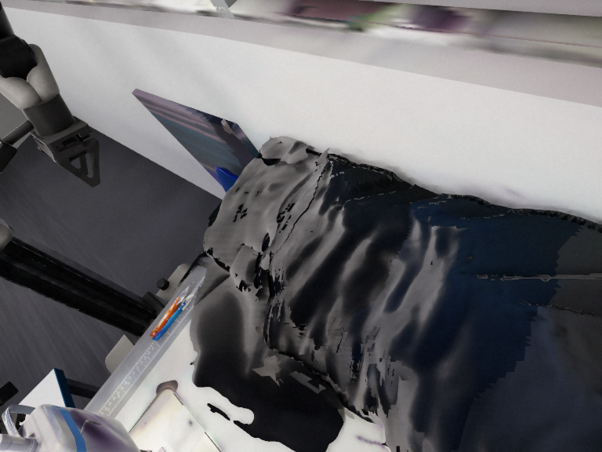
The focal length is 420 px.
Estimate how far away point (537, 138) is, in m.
0.409
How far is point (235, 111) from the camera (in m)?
0.875
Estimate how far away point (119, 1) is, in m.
0.882
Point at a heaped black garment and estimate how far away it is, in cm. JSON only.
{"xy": [260, 187], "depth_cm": 74.9}
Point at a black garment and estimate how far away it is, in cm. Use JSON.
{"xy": [299, 398], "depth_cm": 56.7}
